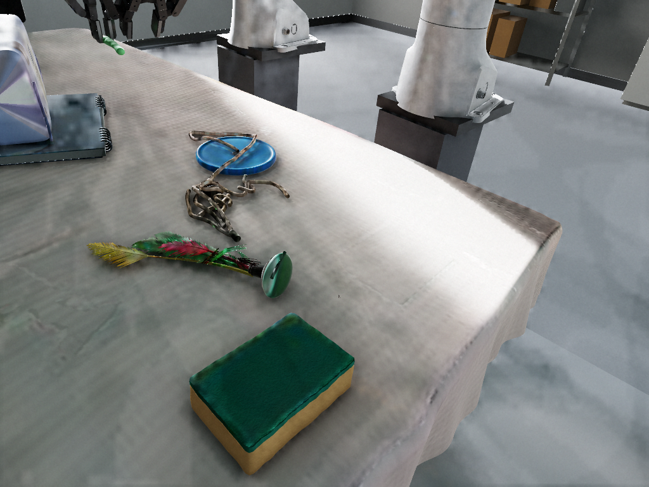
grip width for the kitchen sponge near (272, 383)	7.1cm
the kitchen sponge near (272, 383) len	9.9cm
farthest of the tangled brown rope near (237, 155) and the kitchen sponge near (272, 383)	the tangled brown rope
